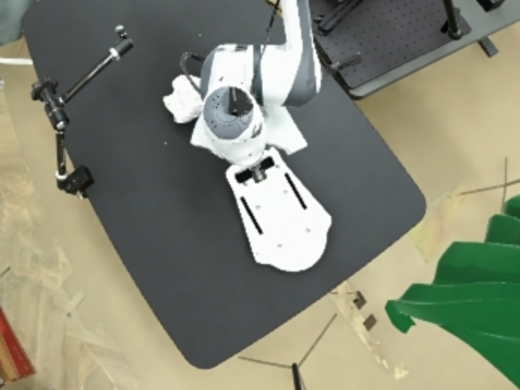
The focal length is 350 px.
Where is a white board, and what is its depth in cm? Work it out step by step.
Position in the image: (304, 243)
Opposite edges: (245, 227), (313, 196)
Apparent size = sqrt((313 - 245)**2 + (227 - 196)**2) = 75 px
Real size ~ 16.4 cm
Depth = focal length * real size / apparent size = 350 * 16.4 / 75 = 76.5 cm
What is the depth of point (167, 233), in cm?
79.9
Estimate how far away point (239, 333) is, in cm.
75.2
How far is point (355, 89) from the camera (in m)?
0.88
